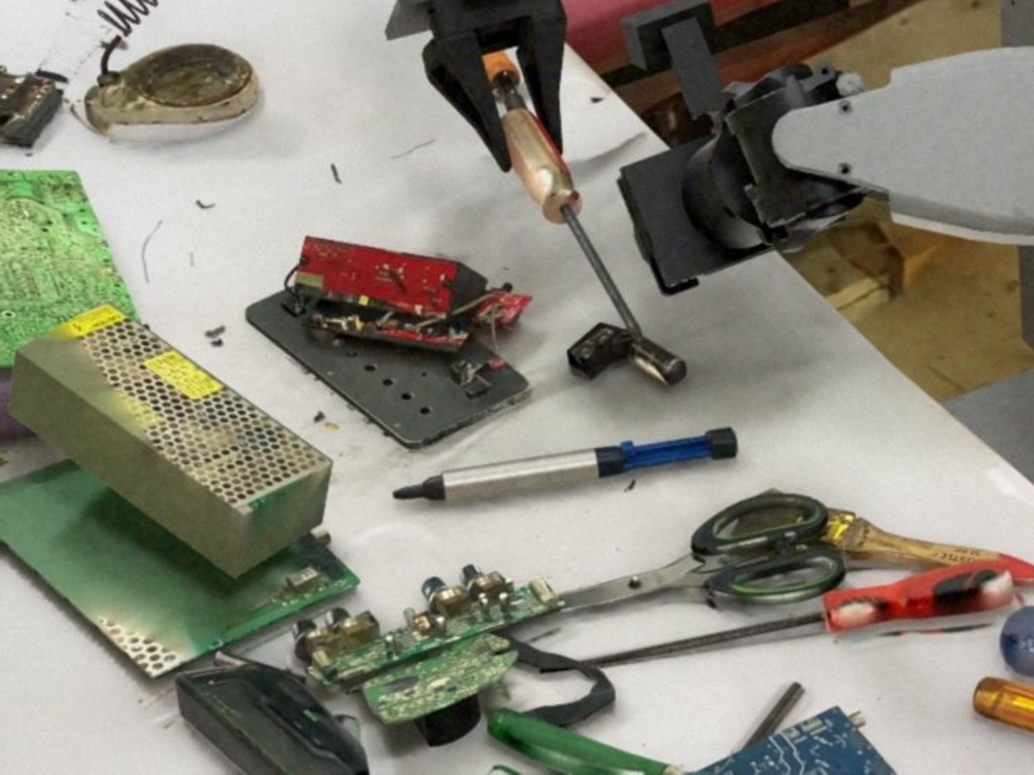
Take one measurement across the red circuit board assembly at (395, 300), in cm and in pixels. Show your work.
Real size ~ 5.1 cm
Edges: (388, 342), (404, 252)
Apparent size = sqrt((404 - 388)**2 + (342 - 252)**2) = 91 px
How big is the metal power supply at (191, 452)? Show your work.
Real size ~ 18.4 cm
Edges: (34, 338), (304, 534)
Apparent size = sqrt((304 - 34)**2 + (534 - 338)**2) = 334 px
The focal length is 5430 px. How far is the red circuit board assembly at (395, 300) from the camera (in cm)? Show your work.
Distance from the camera = focal length * real size / apparent size = 5430 * 5.1 / 91 = 304.3 cm
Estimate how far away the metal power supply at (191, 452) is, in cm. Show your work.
Distance from the camera = focal length * real size / apparent size = 5430 * 18.4 / 334 = 299.1 cm
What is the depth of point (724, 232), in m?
2.731
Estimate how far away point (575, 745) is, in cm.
273.0
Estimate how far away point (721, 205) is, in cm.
269.7
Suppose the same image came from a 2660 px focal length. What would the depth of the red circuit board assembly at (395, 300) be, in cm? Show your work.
Distance from the camera = focal length * real size / apparent size = 2660 * 5.1 / 91 = 149.1 cm
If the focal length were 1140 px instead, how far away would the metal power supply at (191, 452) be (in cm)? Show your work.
Distance from the camera = focal length * real size / apparent size = 1140 * 18.4 / 334 = 62.8 cm
